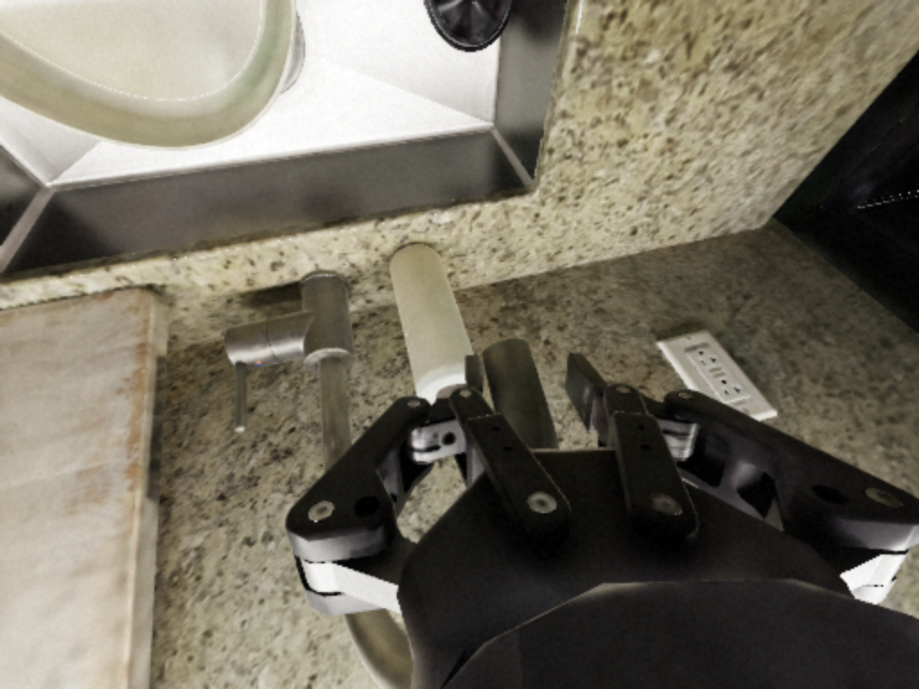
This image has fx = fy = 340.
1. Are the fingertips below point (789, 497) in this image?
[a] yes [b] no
b
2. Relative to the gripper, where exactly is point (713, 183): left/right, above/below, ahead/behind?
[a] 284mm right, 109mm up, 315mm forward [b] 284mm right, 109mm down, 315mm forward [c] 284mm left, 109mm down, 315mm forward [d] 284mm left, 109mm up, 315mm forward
a
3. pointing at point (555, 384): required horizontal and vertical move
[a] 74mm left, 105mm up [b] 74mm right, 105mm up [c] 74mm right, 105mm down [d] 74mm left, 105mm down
c
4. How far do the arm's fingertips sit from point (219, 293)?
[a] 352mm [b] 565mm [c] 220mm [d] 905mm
a
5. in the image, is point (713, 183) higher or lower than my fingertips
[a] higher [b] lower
a
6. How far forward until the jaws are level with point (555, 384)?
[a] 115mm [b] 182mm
b
